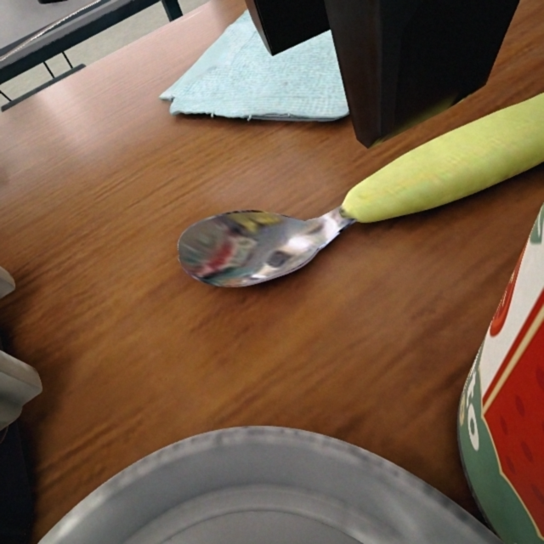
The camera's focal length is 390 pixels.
* **depth reading for the surface at [189, 429]:** 106 millimetres.
* **depth reading for the surface at [393, 276]:** 119 millimetres.
* **depth reading for the surface at [34, 423]:** 119 millimetres.
* **depth reading for the surface at [69, 501]:** 103 millimetres.
* **depth reading for the surface at [279, 419]:** 102 millimetres.
* **depth reading for the surface at [422, 489]:** 40 millimetres.
* **dist the surface at [69, 501] to the surface at [422, 372]:** 98 millimetres.
* **the surface at [422, 372] distance from lens:** 100 millimetres.
